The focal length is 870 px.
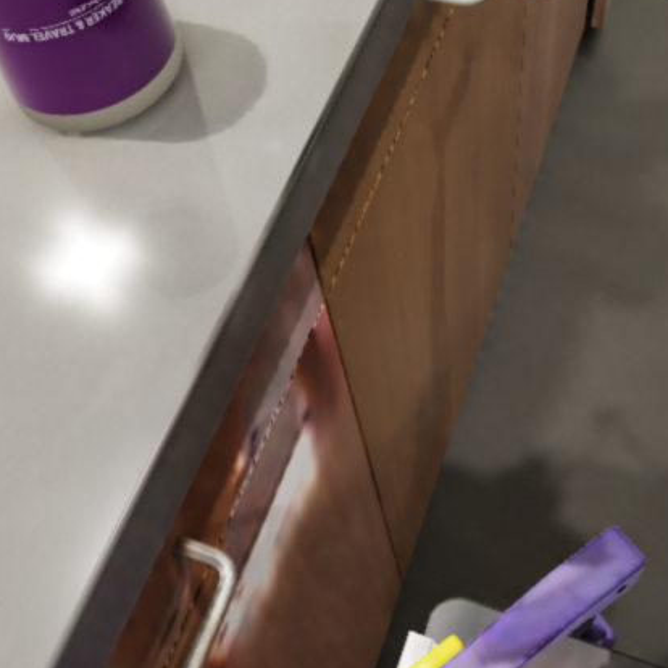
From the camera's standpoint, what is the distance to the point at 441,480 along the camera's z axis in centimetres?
124.3

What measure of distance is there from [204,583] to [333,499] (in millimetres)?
219

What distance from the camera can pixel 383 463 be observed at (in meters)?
0.797

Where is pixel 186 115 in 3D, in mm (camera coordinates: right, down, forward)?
(-67, -99, 390)

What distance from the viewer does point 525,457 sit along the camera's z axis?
1.243 metres

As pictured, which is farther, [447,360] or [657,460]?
[657,460]

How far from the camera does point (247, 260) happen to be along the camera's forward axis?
0.346 m

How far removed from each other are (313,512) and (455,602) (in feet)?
0.861

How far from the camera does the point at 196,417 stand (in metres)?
0.331

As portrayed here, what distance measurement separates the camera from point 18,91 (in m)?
0.380

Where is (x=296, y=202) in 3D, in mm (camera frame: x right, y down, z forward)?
(-16, -57, 371)

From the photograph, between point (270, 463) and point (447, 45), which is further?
point (447, 45)

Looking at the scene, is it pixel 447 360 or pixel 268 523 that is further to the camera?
pixel 447 360

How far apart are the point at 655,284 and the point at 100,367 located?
1180 mm

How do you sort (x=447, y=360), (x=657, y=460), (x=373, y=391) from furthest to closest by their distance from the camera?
(x=657, y=460)
(x=447, y=360)
(x=373, y=391)

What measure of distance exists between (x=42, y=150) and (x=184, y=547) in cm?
19.0

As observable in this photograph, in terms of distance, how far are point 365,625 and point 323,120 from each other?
669 mm

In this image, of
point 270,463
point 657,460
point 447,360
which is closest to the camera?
point 270,463

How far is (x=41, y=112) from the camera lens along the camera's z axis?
1.263 ft

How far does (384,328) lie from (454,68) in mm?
211

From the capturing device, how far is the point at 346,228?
1.693 feet

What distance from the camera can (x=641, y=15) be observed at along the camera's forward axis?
1637mm

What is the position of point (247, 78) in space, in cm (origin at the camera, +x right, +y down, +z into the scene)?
(-4.0, -11.8, 39.7)
